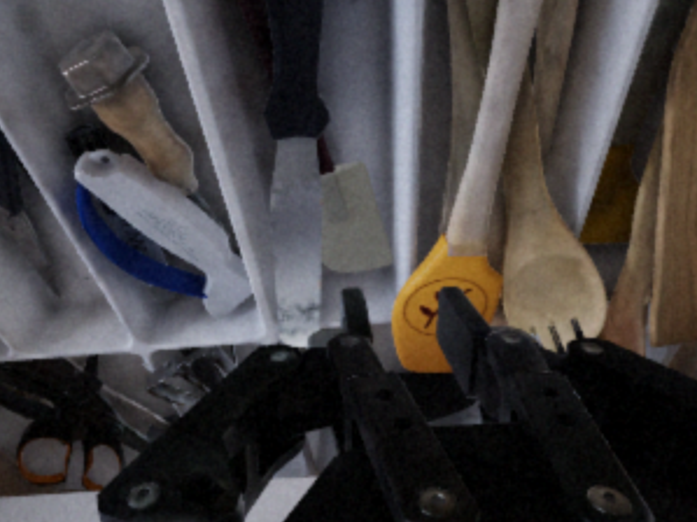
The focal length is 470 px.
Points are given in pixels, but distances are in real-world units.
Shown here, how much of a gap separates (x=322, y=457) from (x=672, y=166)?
0.389 meters

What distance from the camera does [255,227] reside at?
0.882 feet

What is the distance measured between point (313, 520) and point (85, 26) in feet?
0.819

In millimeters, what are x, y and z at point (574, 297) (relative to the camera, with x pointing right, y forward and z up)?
(132, 293, -22)

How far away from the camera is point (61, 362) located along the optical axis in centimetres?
39.2

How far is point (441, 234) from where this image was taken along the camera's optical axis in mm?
276

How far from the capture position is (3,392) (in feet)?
1.263

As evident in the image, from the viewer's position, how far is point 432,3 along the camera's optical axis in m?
0.230

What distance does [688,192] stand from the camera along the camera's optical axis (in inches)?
10.30

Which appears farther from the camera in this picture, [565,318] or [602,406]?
[565,318]

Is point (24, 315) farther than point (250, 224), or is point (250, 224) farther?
point (24, 315)

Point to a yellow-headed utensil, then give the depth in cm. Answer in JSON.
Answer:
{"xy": [458, 248], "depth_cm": 26.2}

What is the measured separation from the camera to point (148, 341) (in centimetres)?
32.2

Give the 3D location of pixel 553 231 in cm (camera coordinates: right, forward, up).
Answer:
(10.9, 26.7, 1.5)

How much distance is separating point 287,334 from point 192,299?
88 millimetres

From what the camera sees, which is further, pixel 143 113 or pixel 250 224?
pixel 250 224

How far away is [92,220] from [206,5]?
0.448 ft

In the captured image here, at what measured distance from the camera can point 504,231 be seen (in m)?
0.278
